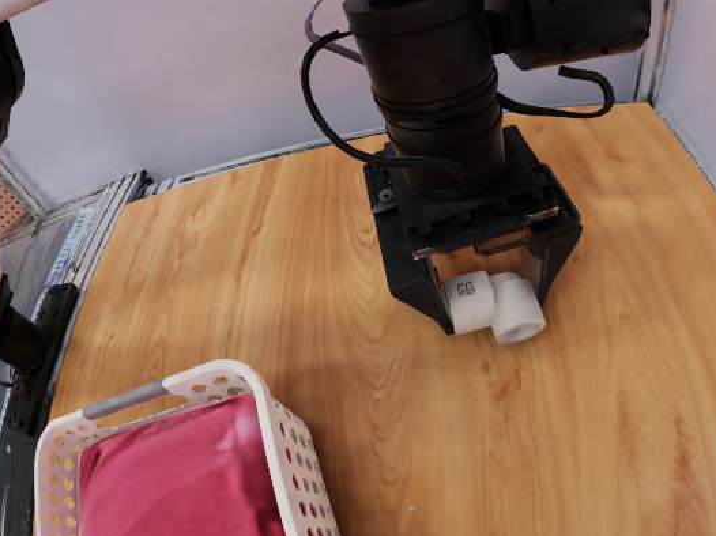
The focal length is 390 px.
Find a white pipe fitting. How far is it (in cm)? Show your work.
Location: (522, 308)
Endpoints: (451, 318), (536, 296)
Apparent size = sqrt((536 - 451)^2 + (318 - 296)^2) = 88 px
Actual size ≈ 5.6 cm
Distance = focal length * actual size / apparent size = 390 * 5.6 / 88 = 24.8 cm
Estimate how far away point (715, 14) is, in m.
0.241
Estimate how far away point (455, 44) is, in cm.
13.2
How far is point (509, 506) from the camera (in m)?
0.193
